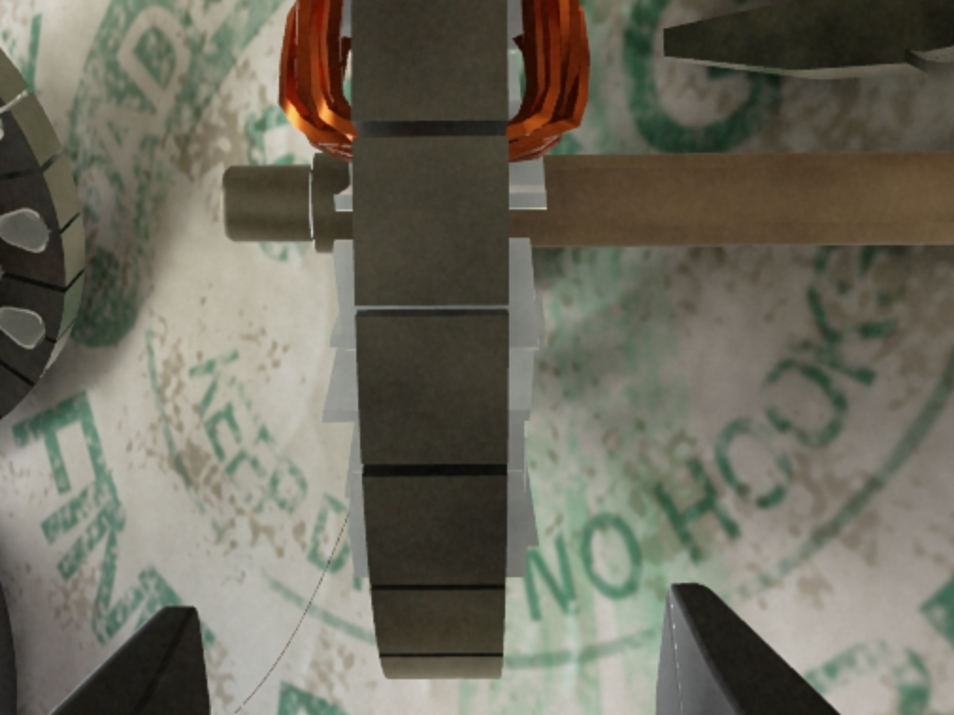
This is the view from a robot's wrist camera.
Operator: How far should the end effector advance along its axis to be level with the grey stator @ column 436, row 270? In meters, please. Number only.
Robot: 0.026
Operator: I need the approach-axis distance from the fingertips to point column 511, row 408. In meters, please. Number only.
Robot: 0.039
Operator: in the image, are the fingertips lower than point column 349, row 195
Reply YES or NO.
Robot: YES
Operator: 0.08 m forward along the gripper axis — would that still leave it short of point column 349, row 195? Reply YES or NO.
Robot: NO
